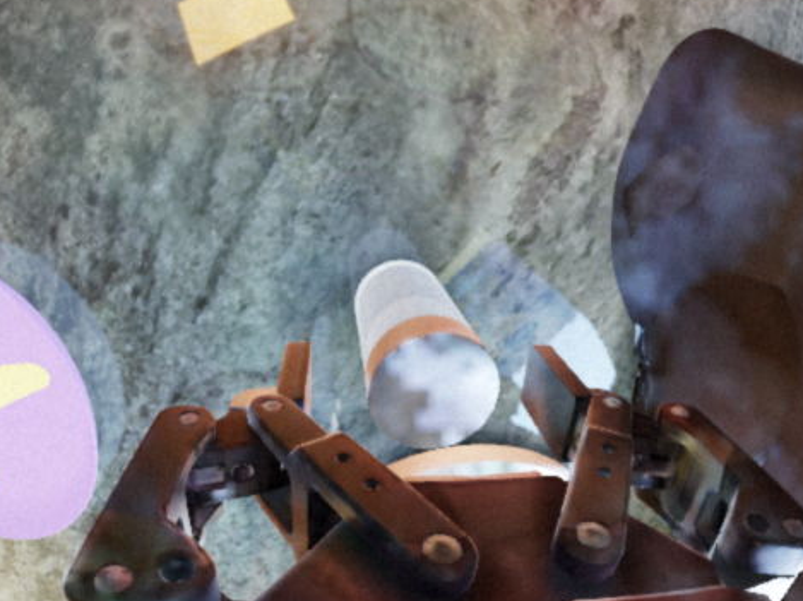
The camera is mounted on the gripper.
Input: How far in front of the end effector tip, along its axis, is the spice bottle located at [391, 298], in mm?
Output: I'd say 29 mm.
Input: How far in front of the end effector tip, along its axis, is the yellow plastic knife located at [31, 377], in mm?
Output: I'd say 39 mm.
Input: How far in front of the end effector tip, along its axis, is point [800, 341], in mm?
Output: I'd say 28 mm.
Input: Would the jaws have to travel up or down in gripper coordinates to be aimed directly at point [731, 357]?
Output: In gripper coordinates, pointing straight at point [731, 357] requires the gripper to move down.
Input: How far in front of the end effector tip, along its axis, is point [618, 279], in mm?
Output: I'd say 80 mm.
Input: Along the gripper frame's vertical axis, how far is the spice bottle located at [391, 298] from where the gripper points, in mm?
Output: The up/down offset of the spice bottle located at [391, 298] from the tool axis, in gripper coordinates, is 13 mm up.
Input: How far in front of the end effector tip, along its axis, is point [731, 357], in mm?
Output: I'd say 42 mm.
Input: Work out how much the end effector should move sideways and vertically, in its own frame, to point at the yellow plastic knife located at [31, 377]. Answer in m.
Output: In the tool frame, pointing the fingers straight at the yellow plastic knife located at [31, 377] calls for a shift of 0.167 m to the left and 0.025 m down.
